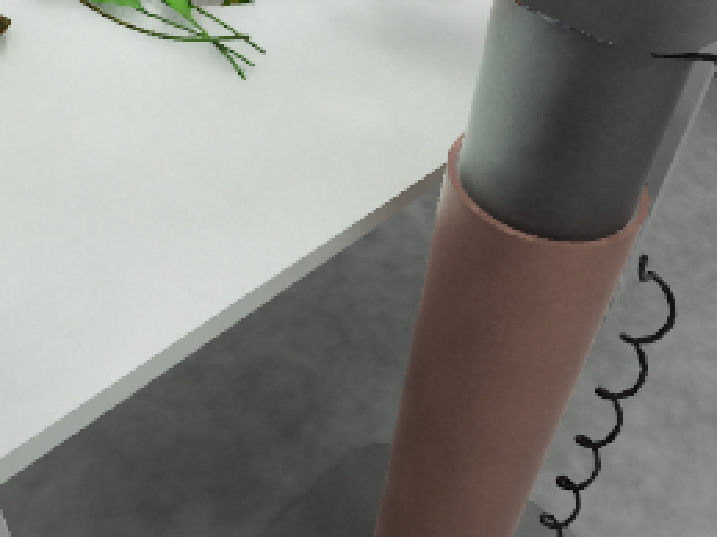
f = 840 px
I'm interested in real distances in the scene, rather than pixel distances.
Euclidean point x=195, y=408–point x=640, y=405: 32 inches
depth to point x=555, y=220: 25 inches
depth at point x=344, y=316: 65 inches
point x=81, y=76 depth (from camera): 34 inches
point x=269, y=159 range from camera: 31 inches
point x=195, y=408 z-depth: 59 inches
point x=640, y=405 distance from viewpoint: 61 inches
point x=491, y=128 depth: 24 inches
